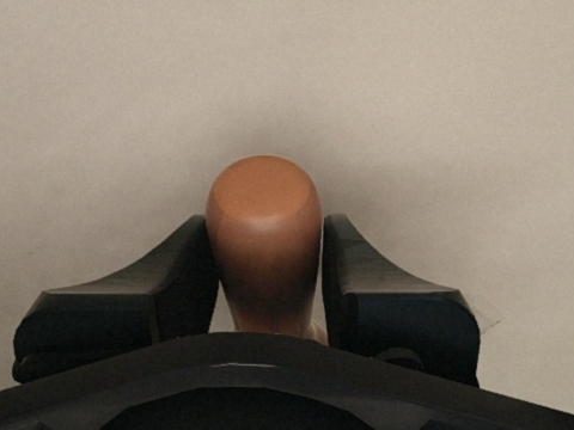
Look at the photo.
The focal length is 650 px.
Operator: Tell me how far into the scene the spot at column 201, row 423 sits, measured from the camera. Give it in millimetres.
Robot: 84
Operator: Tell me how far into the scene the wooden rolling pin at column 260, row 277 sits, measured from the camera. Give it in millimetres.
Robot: 155
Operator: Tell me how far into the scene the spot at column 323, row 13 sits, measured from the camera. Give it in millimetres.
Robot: 228
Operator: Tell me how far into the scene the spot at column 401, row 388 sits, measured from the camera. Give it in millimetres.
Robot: 91
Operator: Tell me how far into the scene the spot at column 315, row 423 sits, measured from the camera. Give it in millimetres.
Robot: 86
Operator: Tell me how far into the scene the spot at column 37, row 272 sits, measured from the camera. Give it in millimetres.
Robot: 341
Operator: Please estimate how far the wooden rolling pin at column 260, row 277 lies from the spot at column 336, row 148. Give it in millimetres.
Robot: 132
